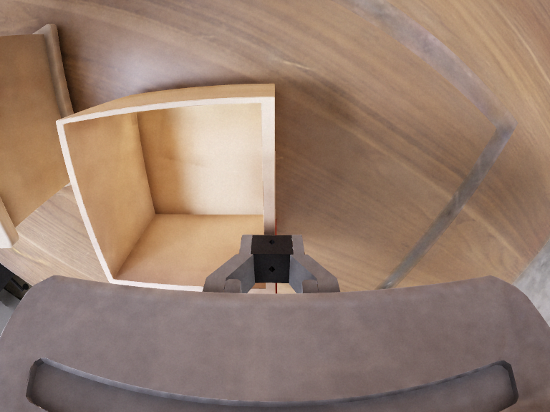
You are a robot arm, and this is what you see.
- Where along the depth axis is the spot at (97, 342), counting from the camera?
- 6.3 cm
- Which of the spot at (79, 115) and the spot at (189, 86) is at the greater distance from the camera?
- the spot at (189, 86)
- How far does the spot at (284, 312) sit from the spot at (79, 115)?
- 12.8 cm
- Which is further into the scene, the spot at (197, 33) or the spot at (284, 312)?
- the spot at (197, 33)
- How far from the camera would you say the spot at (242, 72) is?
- 17.8 cm
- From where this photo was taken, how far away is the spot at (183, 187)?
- 22.0 cm
